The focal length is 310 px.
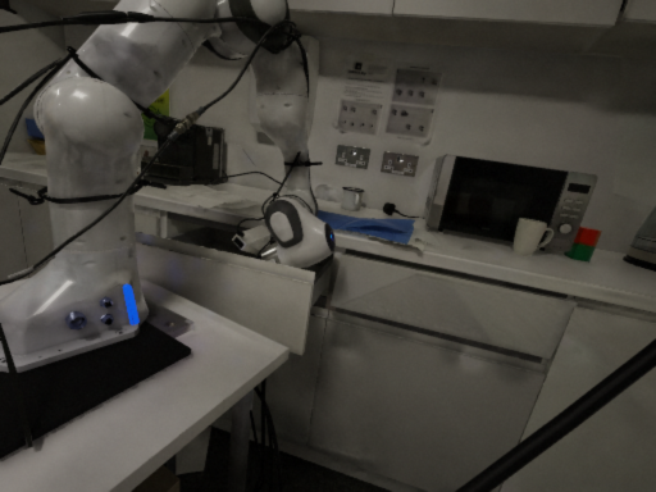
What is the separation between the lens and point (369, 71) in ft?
4.123

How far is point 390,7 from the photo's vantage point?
0.943m

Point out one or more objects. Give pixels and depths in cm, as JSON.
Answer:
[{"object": "blue sheet", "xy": [405, 228], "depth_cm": 94.4}, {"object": "drawer", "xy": [372, 295], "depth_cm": 87.9}, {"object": "cabinet door", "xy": [423, 417], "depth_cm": 92.9}, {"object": "microwave", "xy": [460, 205], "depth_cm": 100.6}]

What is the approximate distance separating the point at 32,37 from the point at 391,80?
1676 millimetres

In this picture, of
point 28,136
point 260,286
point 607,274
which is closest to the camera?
point 260,286

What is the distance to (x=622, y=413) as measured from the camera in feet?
2.567

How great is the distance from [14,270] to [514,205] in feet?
6.097

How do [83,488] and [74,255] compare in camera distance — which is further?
[74,255]

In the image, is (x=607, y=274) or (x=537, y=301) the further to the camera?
(x=607, y=274)

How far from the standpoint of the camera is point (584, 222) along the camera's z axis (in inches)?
47.06

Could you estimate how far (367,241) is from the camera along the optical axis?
0.839 meters

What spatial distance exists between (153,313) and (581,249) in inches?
46.07

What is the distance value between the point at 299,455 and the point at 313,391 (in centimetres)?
35.4

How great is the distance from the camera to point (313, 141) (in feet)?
4.533

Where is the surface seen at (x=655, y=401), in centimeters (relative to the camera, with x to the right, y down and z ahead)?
(80.1, 38.1, 75.6)

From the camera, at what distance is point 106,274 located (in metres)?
0.492

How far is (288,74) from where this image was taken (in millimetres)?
607

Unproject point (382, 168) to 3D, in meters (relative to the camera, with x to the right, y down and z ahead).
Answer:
(0.235, -0.335, 1.333)
